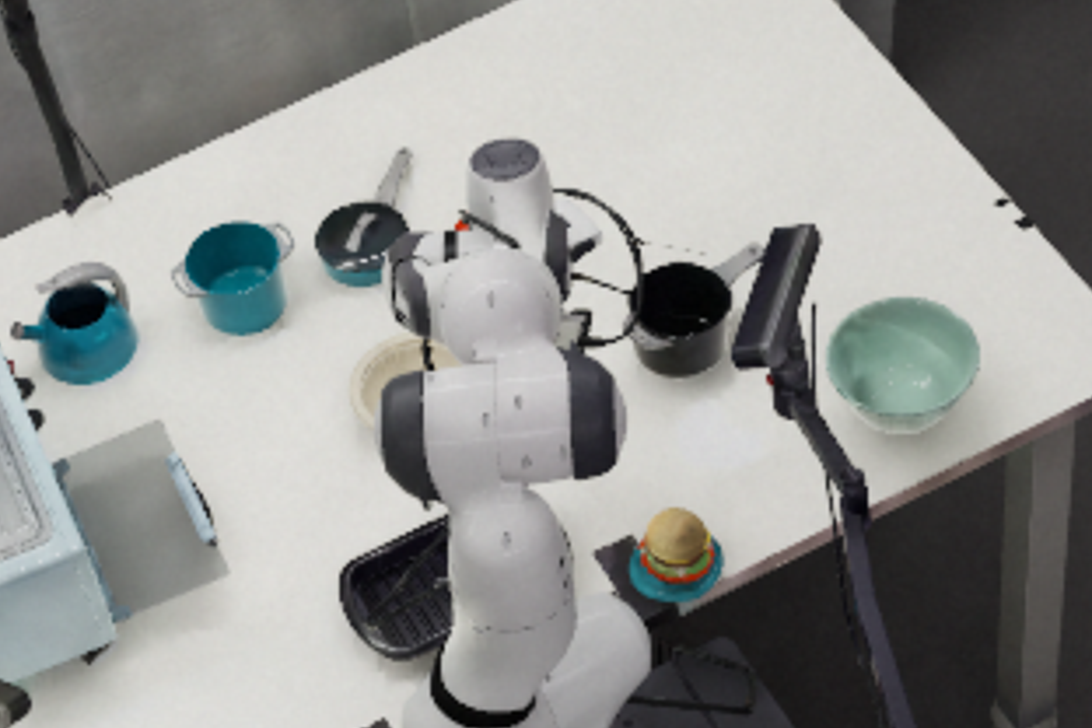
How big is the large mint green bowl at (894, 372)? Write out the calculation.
Real size ≈ 15.3 cm
Edge pixels: (854, 310), (951, 407)
Apparent size = √((951 - 854)² + (407 - 310)²) = 137 px
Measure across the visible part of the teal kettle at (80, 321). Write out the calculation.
Real size ≈ 14.5 cm
Edge pixels: (42, 283), (125, 367)
Apparent size = √((125 - 42)² + (367 - 283)²) = 118 px
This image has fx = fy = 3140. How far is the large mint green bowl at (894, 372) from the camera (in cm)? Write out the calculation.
Depth = focal length × real size / apparent size = 3140 × 15.3 / 137 = 350.7 cm
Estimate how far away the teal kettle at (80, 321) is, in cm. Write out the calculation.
Depth = focal length × real size / apparent size = 3140 × 14.5 / 118 = 385.8 cm
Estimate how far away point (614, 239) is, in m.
3.711
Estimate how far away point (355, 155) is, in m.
3.848
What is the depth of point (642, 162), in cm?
377.4
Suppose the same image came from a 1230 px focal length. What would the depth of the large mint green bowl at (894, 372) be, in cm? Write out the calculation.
Depth = focal length × real size / apparent size = 1230 × 15.3 / 137 = 137.4 cm
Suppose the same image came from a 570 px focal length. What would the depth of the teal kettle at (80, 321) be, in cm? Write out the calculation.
Depth = focal length × real size / apparent size = 570 × 14.5 / 118 = 70.0 cm
